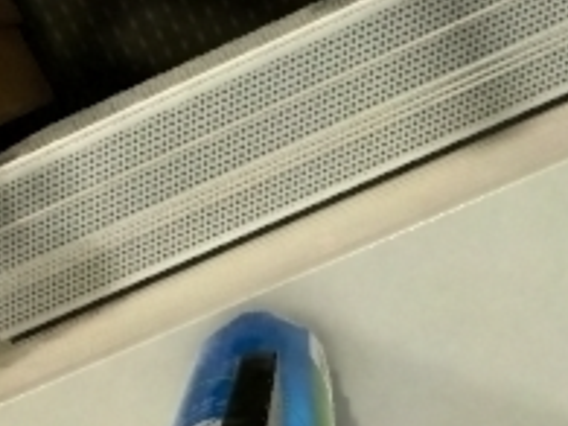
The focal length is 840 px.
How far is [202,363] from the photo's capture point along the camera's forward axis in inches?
15.59

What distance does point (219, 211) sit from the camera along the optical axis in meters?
0.614

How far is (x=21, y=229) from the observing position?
62.1 centimetres

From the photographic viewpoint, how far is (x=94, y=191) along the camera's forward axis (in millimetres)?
612

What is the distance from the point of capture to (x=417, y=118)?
593 mm

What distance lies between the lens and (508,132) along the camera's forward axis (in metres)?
0.592

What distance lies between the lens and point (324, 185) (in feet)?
1.992

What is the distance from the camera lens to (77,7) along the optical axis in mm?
1176

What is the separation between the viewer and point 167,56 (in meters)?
1.188
